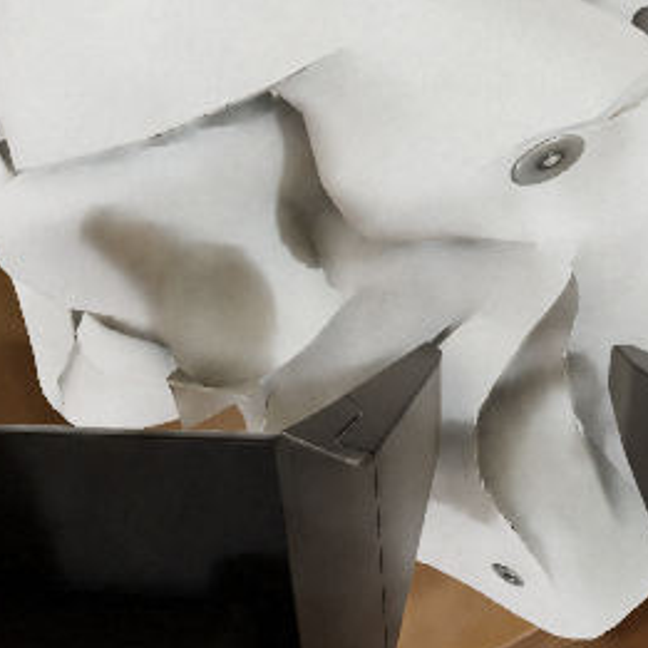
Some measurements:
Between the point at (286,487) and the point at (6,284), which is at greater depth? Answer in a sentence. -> As for the point at (286,487) and the point at (6,284), the farther away is the point at (6,284).
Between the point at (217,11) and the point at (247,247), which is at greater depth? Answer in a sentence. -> As for the point at (217,11) and the point at (247,247), the farther away is the point at (247,247).
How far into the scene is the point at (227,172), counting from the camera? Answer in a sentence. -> The distance from the camera to the point at (227,172) is 94mm.
